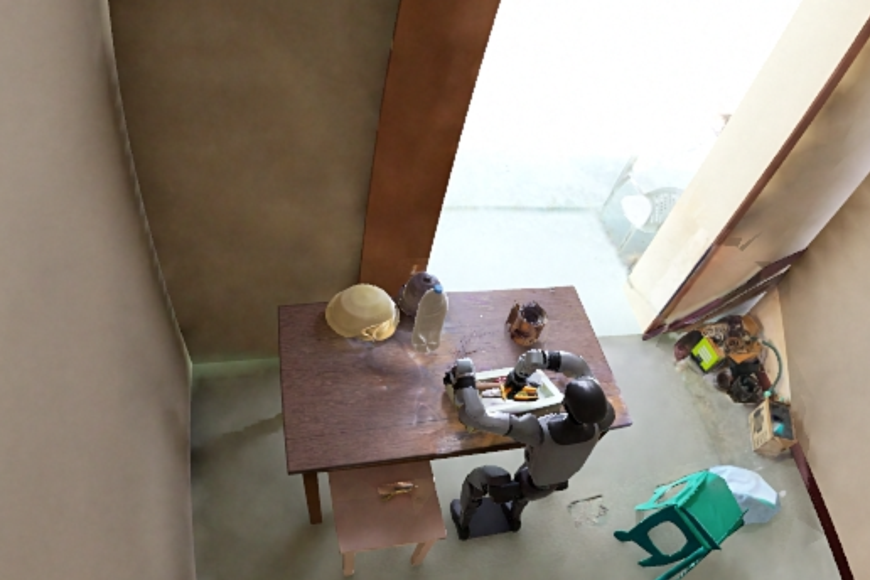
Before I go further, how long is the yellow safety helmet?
0.28 m
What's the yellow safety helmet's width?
0.19 m
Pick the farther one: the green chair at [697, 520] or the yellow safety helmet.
the green chair
